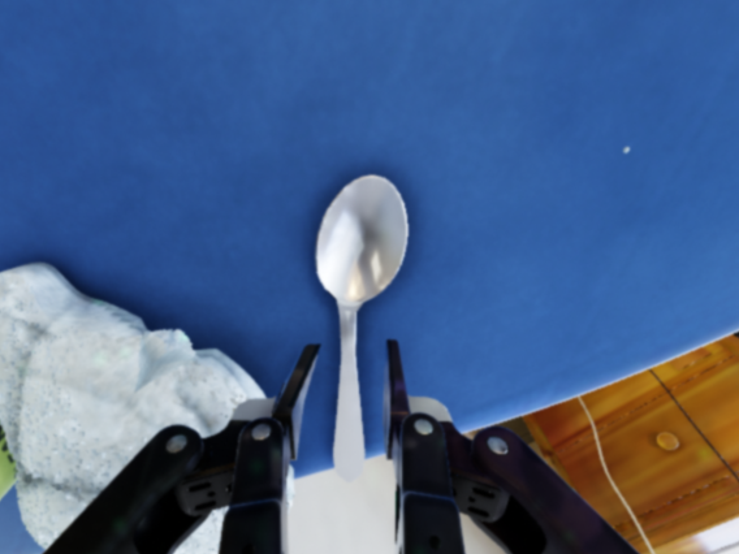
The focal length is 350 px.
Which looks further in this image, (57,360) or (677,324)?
(677,324)

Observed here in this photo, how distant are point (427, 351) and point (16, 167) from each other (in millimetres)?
184

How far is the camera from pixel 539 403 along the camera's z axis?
189mm

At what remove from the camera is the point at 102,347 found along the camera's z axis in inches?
4.64

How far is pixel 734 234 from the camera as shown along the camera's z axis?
0.494ft

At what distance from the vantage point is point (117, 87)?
11.2cm

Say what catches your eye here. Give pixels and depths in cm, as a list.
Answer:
- metal spoon (366, 264): 14.2 cm

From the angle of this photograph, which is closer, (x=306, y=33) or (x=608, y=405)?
(x=306, y=33)

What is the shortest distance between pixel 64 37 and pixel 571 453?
1.251 meters

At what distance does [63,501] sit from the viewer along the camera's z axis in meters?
0.127

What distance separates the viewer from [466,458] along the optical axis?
0.316 feet

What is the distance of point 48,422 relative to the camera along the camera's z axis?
11.7 cm

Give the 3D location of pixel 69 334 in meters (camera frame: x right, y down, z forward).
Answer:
(-0.112, 0.021, 0.122)

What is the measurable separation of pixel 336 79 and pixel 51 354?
141 mm

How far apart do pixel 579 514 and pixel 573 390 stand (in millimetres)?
120

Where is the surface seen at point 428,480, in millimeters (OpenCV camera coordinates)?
(13, 48, 85)

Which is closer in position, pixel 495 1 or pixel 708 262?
pixel 495 1

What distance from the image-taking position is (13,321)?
0.397 feet
